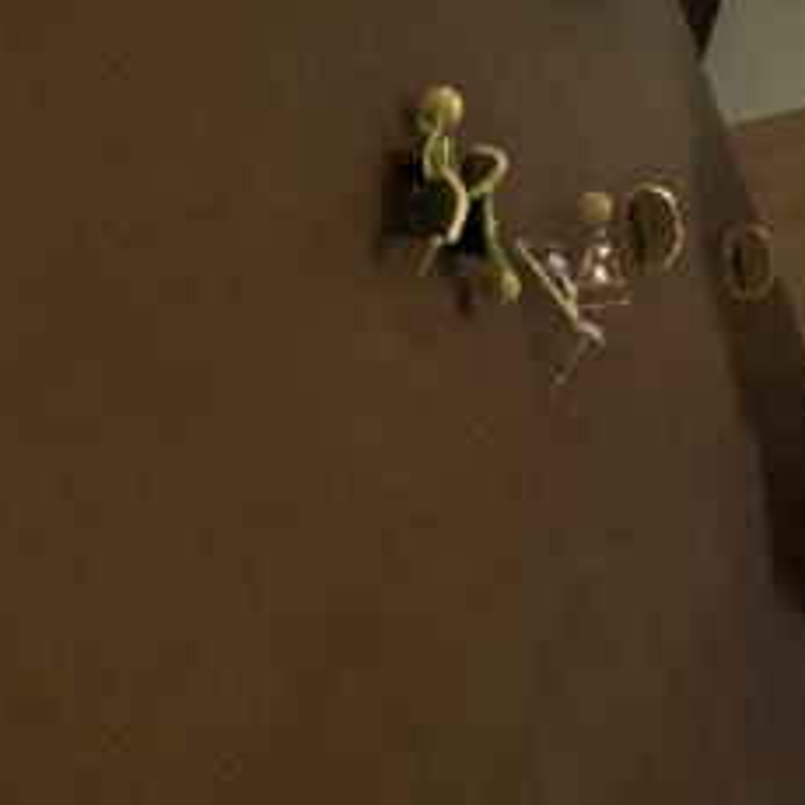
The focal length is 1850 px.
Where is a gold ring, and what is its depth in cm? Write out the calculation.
Position in the image: (659, 204)
Edges: (649, 185), (649, 273)
Size in the image = 273 - 185 = 88 px
True size ≈ 2.0 cm
Depth = focal length × true size / size in the image = 1850 × 2.0 / 88 = 42.0 cm
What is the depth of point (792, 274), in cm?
219.9
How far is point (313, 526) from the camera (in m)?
0.268
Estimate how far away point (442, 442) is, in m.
0.311
